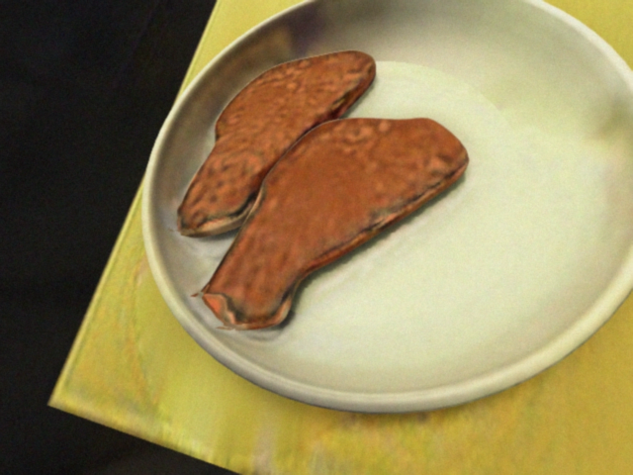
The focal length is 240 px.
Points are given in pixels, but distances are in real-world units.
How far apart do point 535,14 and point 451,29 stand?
3.8 centimetres

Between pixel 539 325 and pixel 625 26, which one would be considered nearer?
pixel 539 325

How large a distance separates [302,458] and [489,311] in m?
0.094

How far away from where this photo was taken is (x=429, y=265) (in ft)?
0.347

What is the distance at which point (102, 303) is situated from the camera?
0.144 metres

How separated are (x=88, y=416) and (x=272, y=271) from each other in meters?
0.122

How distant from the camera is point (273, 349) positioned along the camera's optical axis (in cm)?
9.8

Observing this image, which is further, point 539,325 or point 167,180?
point 167,180

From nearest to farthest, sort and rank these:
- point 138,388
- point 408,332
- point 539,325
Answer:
point 539,325, point 408,332, point 138,388

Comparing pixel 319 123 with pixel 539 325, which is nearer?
pixel 539 325

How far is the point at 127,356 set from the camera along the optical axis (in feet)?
0.424

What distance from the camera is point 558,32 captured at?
103 mm

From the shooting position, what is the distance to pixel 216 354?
85 millimetres

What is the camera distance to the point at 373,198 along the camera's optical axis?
0.361 ft

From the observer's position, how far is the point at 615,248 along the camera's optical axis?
0.246 feet

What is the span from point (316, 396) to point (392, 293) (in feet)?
0.167

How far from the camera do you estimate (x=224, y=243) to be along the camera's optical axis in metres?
0.132

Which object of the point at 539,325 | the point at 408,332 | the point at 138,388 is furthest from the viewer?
the point at 138,388

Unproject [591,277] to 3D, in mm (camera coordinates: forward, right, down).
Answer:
(76, 86, 12)

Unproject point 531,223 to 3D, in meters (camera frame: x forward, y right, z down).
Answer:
(0.102, 0.090, -0.006)

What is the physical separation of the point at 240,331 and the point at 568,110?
0.553ft

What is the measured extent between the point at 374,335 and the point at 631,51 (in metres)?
0.194

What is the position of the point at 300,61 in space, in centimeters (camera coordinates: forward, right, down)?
(15.3, -1.0, -11.0)
